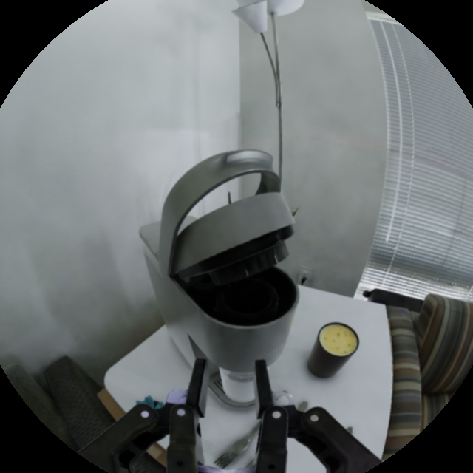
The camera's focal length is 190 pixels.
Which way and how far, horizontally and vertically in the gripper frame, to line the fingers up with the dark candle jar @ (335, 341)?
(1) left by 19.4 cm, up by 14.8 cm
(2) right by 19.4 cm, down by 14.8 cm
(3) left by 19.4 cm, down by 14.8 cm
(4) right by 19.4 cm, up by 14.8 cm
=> 2
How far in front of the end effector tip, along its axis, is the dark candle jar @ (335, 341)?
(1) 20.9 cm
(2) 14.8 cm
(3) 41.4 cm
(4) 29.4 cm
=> 2
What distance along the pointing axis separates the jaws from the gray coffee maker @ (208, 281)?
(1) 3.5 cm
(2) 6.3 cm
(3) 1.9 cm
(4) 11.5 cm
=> 4
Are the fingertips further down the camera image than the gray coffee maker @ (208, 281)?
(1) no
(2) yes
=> 2
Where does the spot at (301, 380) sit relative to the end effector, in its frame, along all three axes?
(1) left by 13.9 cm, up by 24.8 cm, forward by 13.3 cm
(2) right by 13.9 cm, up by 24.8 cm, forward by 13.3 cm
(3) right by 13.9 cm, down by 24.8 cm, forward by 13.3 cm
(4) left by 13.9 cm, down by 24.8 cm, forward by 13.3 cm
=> 3
